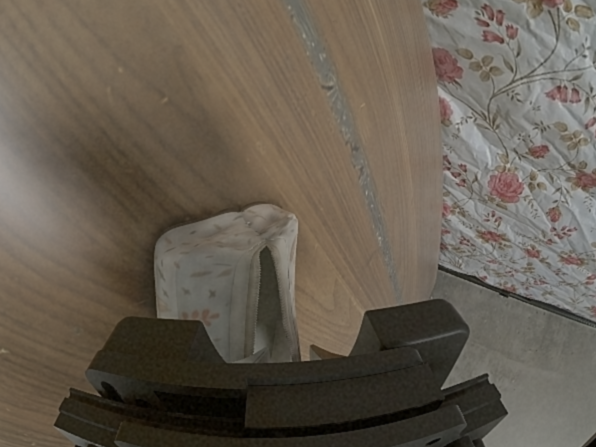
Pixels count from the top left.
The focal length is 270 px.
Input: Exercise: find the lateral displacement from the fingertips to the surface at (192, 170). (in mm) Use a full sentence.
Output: The arm's lateral step to align the jaws with the surface at (192, 170) is 43 millimeters left.
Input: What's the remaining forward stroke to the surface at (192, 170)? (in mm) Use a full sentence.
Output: Along the tool axis, the surface at (192, 170) sits beyond the tool tip by 7 millimeters.
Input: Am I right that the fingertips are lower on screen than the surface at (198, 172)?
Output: Yes.
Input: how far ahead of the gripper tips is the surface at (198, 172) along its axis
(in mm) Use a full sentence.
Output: Measured along the approach axis, the fingertips are short of the surface at (198, 172) by 9 millimeters.
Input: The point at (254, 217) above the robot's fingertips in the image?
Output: Yes.
